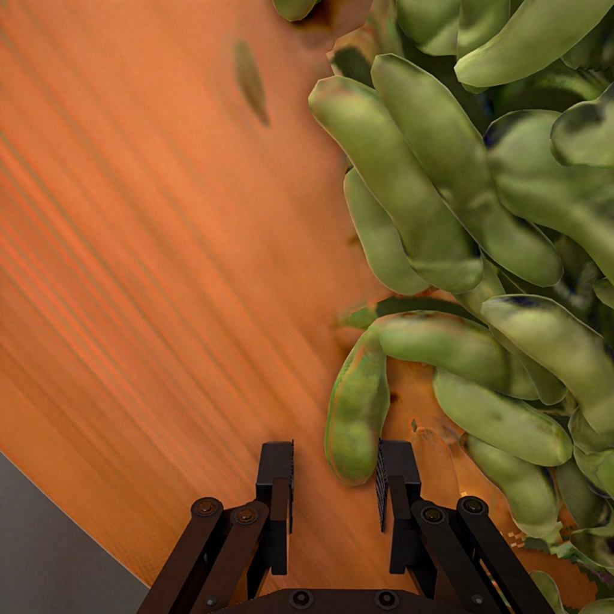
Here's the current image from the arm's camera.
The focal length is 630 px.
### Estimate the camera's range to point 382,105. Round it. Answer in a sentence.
Its depth is about 12cm.

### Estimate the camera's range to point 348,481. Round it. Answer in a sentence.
Its depth is about 18cm.

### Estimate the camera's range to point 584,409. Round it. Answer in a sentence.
Its depth is about 14cm.

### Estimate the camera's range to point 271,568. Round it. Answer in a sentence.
Its depth is about 15cm.

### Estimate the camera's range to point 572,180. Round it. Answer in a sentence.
Its depth is about 11cm.

